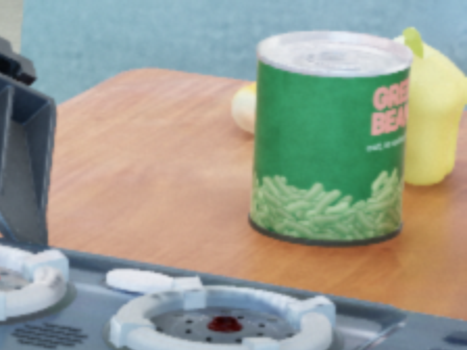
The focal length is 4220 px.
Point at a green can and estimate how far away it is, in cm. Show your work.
Location: (303, 161)
Opposite edges: (254, 135), (406, 143)
Size in the image = √((406 − 254)² + (143 − 135)²) = 152 px
Physical size ≈ 6.6 cm
Depth = focal length × physical size ÷ size in the image = 4220 × 6.6 ÷ 152 = 183.2 cm
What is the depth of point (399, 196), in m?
1.85
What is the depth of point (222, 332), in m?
1.58
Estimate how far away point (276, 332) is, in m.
1.59
